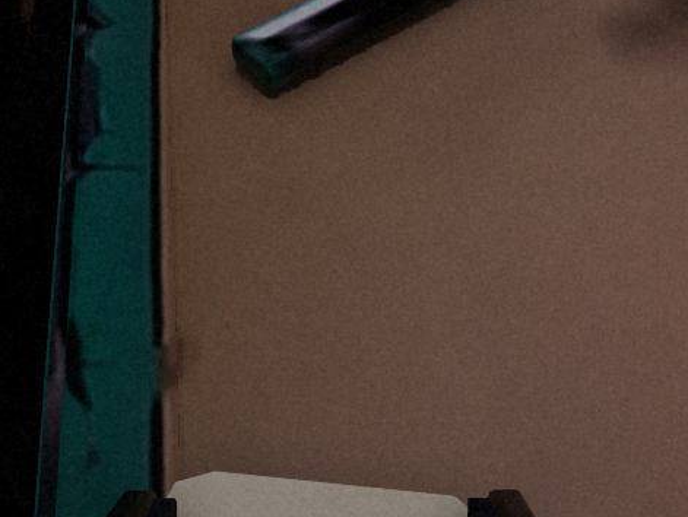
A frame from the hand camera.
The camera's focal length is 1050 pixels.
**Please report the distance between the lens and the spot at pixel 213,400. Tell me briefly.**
About 20.8 centimetres.

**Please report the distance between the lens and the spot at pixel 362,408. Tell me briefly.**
About 20.6 centimetres.

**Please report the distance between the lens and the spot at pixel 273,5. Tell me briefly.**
About 29.0 centimetres.

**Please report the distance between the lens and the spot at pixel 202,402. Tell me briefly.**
About 20.8 centimetres.

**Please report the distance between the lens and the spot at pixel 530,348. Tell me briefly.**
About 21.5 centimetres.

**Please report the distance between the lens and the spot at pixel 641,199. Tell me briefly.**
About 24.1 centimetres.

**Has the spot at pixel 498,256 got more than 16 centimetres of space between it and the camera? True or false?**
true

